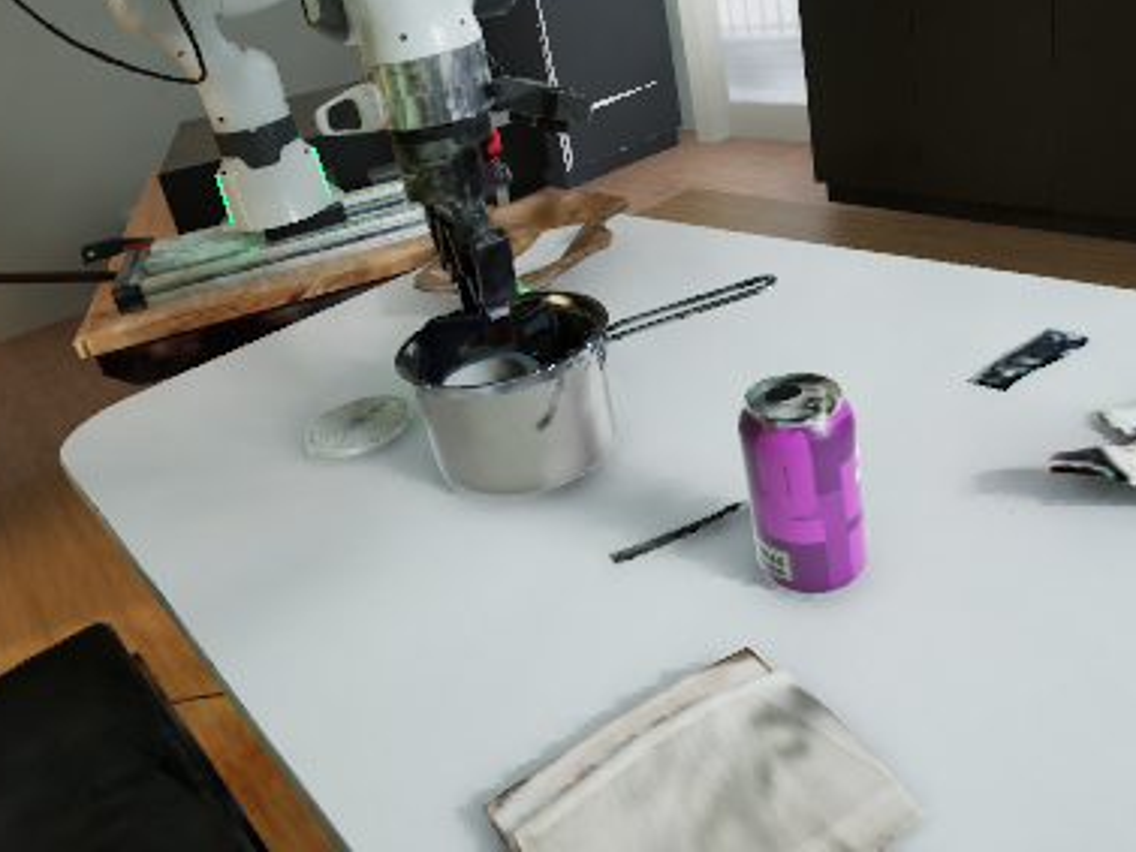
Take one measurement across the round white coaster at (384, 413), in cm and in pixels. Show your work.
Actual size ~ 10.1 cm
Opposite edges: (304, 444), (409, 409)
Size in the image = sqrt((409 - 304)**2 + (444 - 409)**2) = 111 px
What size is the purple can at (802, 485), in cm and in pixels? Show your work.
Actual size ~ 13.0 cm
Opposite edges: (792, 373), (813, 593)
Size in the image = sqrt((813 - 792)**2 + (593 - 373)**2) = 221 px
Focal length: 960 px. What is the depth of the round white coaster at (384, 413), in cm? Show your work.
Depth = focal length * actual size / size in the image = 960 * 10.1 / 111 = 87.4 cm
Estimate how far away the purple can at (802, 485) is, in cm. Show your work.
Depth = focal length * actual size / size in the image = 960 * 13.0 / 221 = 56.5 cm
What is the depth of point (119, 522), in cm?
84.4
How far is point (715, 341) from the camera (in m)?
0.908
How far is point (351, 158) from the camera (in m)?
1.731
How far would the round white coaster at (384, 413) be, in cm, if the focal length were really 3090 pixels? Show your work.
Depth = focal length * actual size / size in the image = 3090 * 10.1 / 111 = 281.2 cm
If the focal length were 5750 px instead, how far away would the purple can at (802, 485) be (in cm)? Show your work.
Depth = focal length * actual size / size in the image = 5750 * 13.0 / 221 = 338.2 cm
